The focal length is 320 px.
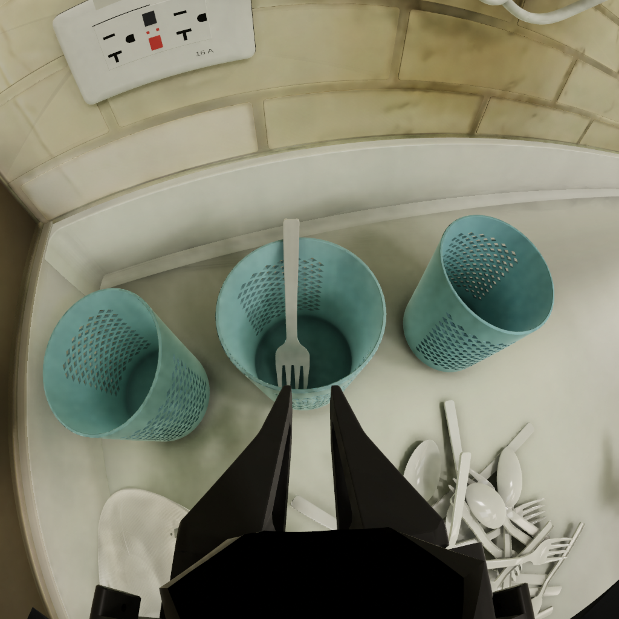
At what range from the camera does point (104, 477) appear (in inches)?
8.23

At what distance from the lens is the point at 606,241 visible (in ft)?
1.10

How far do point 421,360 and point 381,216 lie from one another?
0.533ft

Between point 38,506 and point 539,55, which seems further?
point 539,55

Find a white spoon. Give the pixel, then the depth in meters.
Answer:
(479, 494), 0.184 meters

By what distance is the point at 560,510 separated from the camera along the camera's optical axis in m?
0.19

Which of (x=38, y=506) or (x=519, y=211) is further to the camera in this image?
(x=519, y=211)

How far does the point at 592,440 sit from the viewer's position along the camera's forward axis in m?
0.22

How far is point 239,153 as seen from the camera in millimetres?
232

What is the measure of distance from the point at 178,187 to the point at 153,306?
121mm

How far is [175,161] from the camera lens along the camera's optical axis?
0.22 metres

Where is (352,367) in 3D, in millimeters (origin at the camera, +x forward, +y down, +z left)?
(252, 47, -35)

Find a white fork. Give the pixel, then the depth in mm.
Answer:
[289,349], 229 mm

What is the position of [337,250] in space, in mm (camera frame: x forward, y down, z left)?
(186, -35, -17)

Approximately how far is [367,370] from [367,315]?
7.8 cm

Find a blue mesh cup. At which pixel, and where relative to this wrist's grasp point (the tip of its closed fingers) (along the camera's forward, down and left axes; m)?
(158, 375), offset (0.020, -0.001, 0.080)

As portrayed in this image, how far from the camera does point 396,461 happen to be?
22.7cm

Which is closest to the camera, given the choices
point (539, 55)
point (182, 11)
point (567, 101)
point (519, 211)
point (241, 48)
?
point (182, 11)

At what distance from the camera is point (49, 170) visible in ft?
0.57

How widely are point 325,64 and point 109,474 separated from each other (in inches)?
14.71
